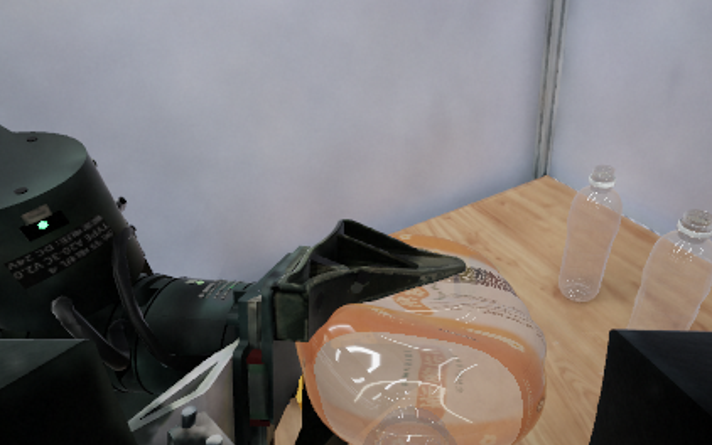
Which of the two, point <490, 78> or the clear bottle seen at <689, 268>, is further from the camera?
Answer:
Looks like point <490, 78>.
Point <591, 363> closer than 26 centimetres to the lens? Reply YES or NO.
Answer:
NO
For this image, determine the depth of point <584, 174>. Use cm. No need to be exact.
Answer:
That's 75 centimetres.
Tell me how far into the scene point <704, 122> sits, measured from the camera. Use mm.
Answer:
495 millimetres, roughly.
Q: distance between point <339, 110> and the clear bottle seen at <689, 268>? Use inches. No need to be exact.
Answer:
21 inches
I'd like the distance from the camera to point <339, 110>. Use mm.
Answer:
Approximately 656 millimetres.
